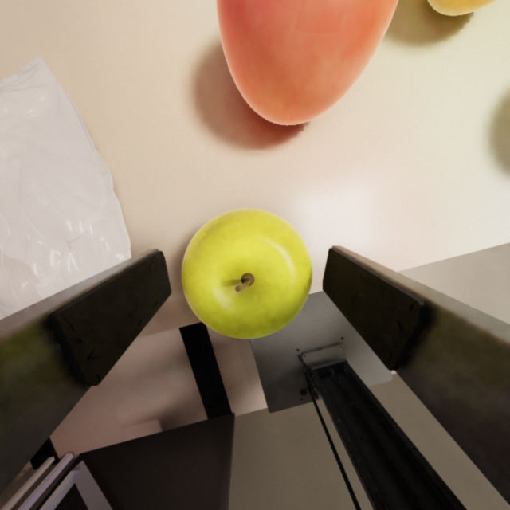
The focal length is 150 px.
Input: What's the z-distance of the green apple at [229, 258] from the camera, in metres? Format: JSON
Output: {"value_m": 0.061}
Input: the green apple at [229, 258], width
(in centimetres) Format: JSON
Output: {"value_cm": 5.5}
